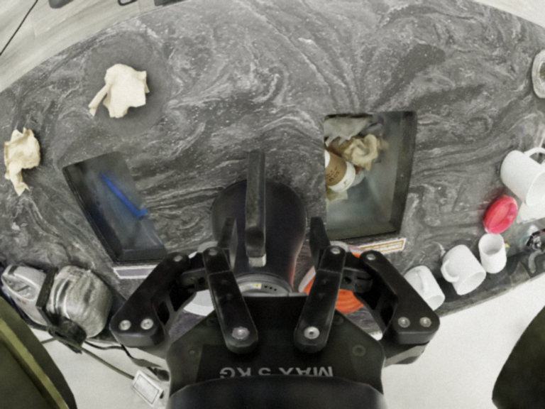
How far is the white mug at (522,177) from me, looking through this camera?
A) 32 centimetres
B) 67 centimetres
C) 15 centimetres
A
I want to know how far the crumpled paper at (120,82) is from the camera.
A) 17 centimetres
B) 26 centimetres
B
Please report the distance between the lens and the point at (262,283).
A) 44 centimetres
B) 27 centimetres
B
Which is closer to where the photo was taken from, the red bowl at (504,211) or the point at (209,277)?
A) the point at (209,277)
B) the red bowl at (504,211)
A
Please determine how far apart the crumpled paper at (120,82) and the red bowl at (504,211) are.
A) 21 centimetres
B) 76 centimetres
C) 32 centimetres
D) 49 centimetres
B
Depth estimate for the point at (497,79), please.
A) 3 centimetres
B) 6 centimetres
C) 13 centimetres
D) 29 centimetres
D
